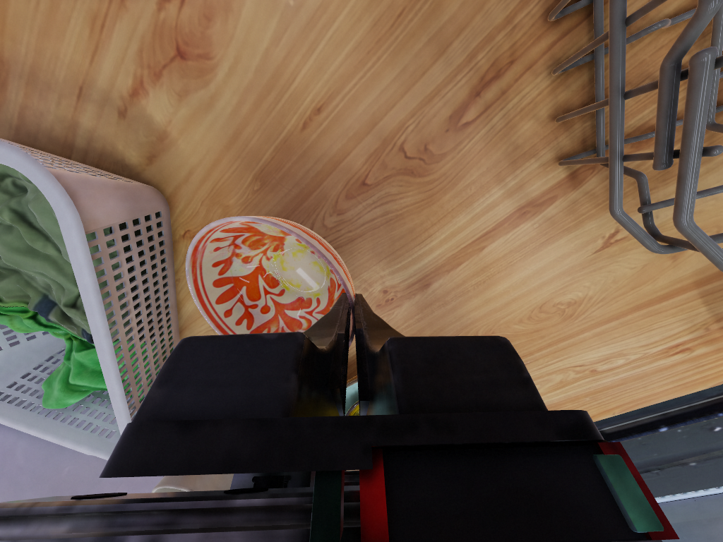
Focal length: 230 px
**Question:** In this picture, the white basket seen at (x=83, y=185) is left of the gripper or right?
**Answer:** Left

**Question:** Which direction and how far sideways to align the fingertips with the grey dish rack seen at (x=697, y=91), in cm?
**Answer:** Right 12.6 centimeters

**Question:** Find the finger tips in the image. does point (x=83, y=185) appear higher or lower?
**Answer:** Higher

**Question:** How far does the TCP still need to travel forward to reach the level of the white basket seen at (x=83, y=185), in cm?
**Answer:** Roughly 7.4 centimeters

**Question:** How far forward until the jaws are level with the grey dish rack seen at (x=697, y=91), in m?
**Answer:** Roughly 0.015 meters

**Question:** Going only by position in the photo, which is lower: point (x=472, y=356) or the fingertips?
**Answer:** Point (x=472, y=356)

